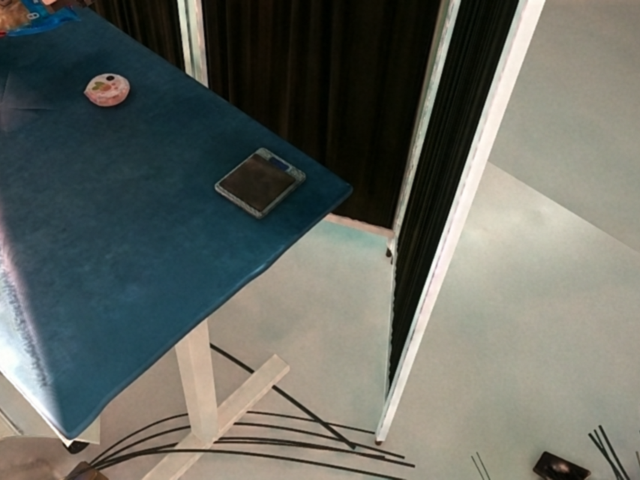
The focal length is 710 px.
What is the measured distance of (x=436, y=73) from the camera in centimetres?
154.3

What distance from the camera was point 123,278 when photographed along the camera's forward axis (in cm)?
108.1

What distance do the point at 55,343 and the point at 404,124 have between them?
0.990 meters

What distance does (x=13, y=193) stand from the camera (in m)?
1.168

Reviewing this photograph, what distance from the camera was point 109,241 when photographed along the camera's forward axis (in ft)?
3.681

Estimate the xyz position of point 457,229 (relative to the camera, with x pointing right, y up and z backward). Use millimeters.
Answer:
(203, 15, -1054)

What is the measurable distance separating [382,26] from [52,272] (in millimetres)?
849

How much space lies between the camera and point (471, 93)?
3.587ft

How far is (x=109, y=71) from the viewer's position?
136.8cm

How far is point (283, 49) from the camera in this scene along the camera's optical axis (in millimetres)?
1623

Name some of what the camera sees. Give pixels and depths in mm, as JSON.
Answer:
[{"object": "digital scale", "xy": [277, 176], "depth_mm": 1206}]

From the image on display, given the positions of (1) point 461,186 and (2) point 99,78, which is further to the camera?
(2) point 99,78

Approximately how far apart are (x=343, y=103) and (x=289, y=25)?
0.229 metres

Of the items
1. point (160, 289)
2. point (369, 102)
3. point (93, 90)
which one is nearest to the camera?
point (160, 289)

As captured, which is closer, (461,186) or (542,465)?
(461,186)

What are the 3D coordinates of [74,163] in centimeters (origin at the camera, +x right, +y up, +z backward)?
(-42.5, 13.2, -121.7)

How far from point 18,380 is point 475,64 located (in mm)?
809

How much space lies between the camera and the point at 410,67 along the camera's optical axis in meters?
1.556
